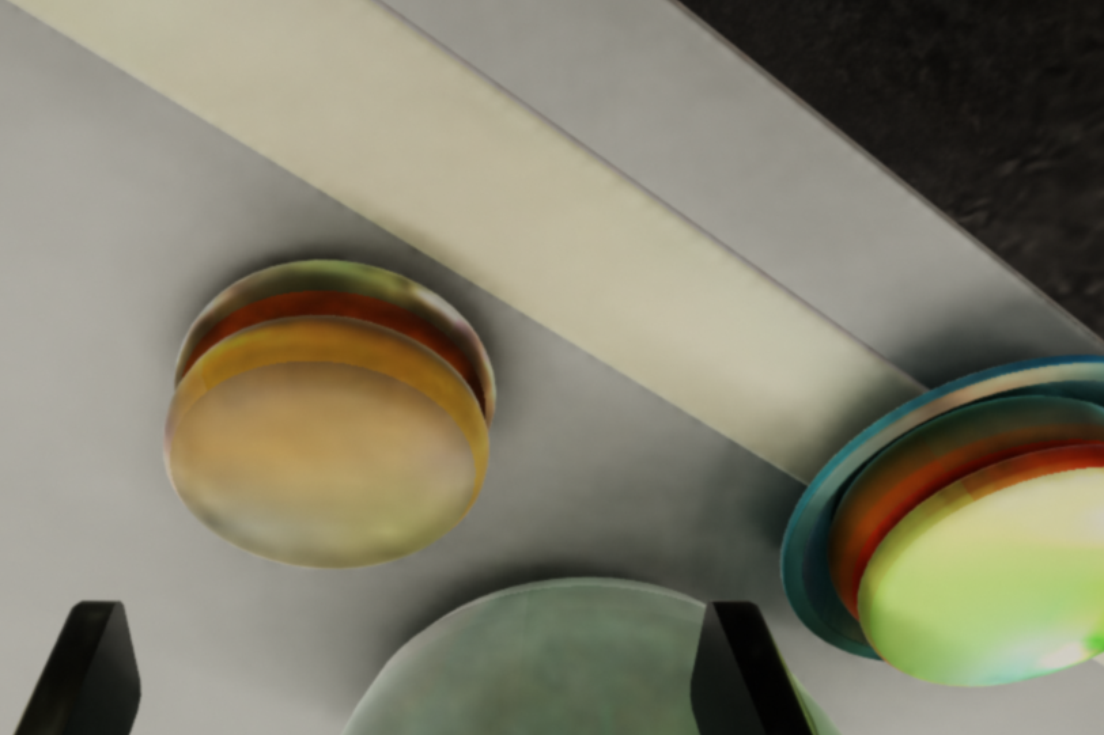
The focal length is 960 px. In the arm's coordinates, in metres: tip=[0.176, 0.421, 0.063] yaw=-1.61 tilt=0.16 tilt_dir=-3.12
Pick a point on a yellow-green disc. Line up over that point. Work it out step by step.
Yellow-green disc: pixel (1005, 613)
Going straight down, the gripper lands at: (413, 458)
Offset right in the image ≈ 0.131 m
Offset up in the image ≈ -0.047 m
Image right, in the arm's axes = (cos(yaw), sin(yaw)) = (cos(-1.61), sin(-1.61)) = (-0.039, -0.999)
Image up, in the arm's axes = (-sin(yaw), cos(yaw)) = (0.999, -0.039)
Move = offset right × image right + offset up × image up = 0.131 × (-0.039, -0.999) + (-0.047) × (0.999, -0.039) = (-0.052, -0.129) m
Goal = tip + move = (0.176, 0.421) + (-0.052, -0.129) = (0.124, 0.292) m
Length of the move = √((-0.052)² + (-0.129)²) = 0.139 m
Lined up before moving (within 0.02 m)? 0.139 ≥ 0.02, so no
